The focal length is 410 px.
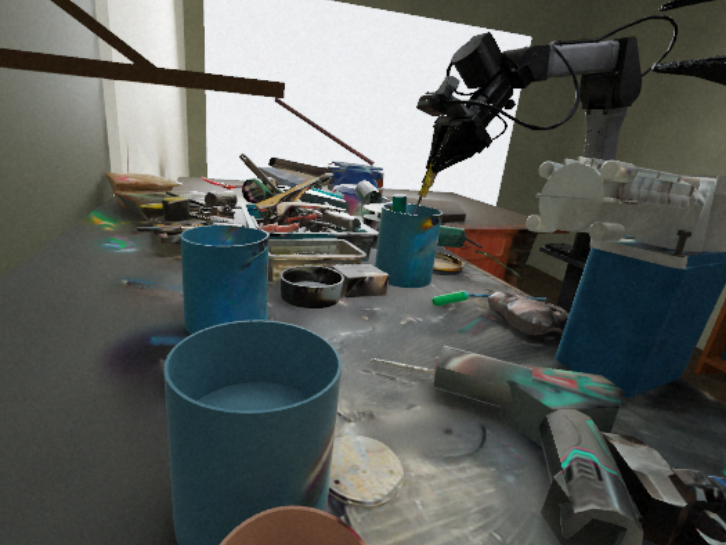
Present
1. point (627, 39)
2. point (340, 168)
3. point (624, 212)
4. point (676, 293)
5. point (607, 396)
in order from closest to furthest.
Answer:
point (624, 212)
point (607, 396)
point (676, 293)
point (627, 39)
point (340, 168)

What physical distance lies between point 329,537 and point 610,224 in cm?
31.9

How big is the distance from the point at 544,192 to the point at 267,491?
1.128 ft

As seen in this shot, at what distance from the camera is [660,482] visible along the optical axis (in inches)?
12.23

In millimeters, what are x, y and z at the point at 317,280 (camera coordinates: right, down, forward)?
(-78, 13, 692)

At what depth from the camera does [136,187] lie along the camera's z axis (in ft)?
3.425

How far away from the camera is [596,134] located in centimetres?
90.5

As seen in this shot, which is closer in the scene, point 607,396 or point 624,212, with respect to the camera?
point 624,212

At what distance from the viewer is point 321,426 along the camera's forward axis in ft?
0.770

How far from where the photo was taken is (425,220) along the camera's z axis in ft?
2.298

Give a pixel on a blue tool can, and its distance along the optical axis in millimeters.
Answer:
[421,231], 706 millimeters

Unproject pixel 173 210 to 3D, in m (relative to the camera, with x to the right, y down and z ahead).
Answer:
(-0.410, -0.133, 0.875)

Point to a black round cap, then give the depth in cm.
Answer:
[311, 281], 69.3 cm

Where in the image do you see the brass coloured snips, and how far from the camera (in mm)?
[282,202], 962 mm

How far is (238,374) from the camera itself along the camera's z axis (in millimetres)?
307

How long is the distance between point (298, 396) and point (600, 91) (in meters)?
0.903

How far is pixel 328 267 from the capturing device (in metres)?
0.709

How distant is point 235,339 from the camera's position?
29.6 centimetres

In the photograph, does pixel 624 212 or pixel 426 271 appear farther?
pixel 426 271

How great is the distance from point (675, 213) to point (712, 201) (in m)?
0.067
